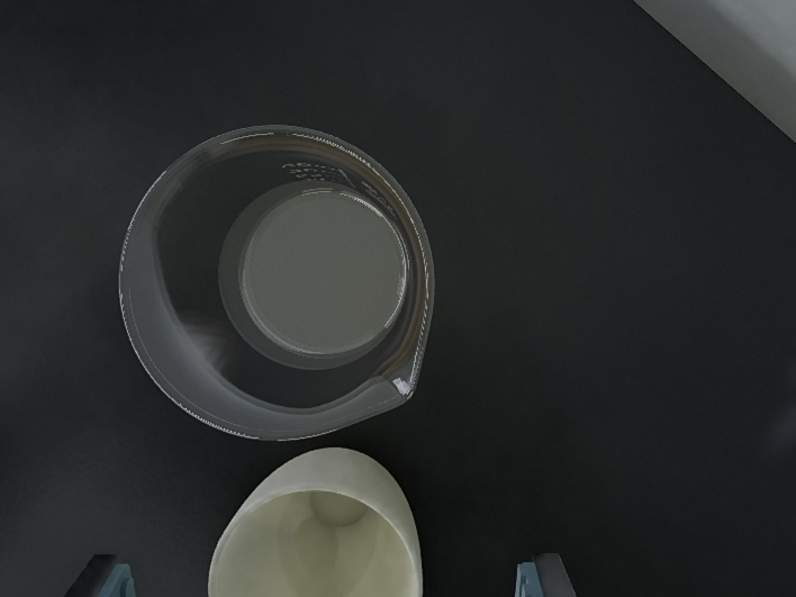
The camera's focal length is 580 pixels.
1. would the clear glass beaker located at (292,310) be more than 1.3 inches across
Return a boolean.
True
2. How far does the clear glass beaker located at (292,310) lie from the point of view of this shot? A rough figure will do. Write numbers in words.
Five inches.
